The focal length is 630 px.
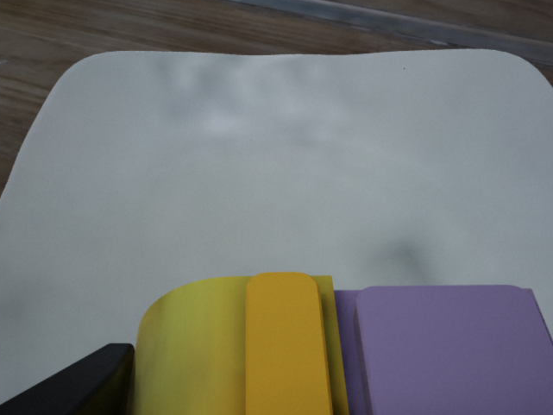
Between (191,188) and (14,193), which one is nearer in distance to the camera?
(14,193)

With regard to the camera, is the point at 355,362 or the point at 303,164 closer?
the point at 355,362

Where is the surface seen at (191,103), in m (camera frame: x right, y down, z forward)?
(-0.035, -0.044, 0.260)

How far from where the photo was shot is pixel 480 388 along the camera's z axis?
0.270 ft

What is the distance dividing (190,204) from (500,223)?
0.112 meters

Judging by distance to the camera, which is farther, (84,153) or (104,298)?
(84,153)

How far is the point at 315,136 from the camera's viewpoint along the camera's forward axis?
0.256 meters

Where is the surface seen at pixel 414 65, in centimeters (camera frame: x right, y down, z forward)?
(5.9, -6.1, 26.7)

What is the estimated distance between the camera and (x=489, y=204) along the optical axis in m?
0.228

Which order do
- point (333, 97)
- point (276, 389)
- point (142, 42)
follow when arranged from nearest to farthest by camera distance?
point (276, 389), point (333, 97), point (142, 42)

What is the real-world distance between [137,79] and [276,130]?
2.44 inches

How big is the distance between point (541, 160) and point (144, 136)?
15.1cm

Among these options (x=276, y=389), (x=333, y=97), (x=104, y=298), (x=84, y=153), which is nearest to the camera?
(x=276, y=389)

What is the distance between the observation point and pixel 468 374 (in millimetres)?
84

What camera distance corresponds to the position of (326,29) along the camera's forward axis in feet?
1.064

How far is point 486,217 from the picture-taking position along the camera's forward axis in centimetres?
22.5

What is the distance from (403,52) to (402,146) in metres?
0.048

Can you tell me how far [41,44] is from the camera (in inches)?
12.36

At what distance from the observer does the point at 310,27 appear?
1.070 feet

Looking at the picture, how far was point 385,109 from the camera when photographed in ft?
0.853

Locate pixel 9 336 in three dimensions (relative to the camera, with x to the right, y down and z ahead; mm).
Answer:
(-78, 37, 181)

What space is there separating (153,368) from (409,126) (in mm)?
188

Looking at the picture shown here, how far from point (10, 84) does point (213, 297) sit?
0.788 ft
